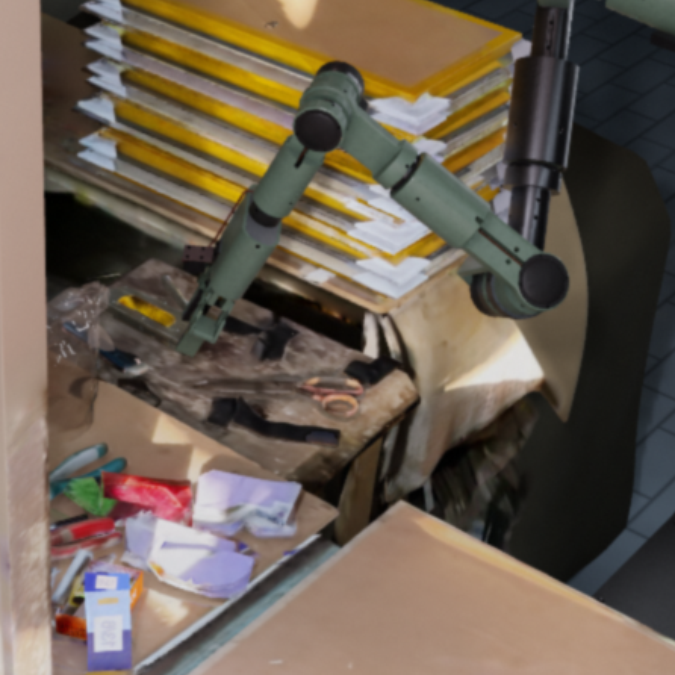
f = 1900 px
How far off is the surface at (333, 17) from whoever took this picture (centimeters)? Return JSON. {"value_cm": 236}
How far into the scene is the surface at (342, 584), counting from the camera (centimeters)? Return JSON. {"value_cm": 193}
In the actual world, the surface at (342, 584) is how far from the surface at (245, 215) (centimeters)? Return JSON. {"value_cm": 42}
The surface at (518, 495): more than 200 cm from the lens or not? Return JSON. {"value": true}
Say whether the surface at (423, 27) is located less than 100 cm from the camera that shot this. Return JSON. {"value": false}
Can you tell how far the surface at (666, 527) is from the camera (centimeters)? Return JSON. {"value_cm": 282}
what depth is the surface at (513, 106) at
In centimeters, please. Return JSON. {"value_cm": 216}
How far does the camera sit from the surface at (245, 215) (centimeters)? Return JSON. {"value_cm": 207}
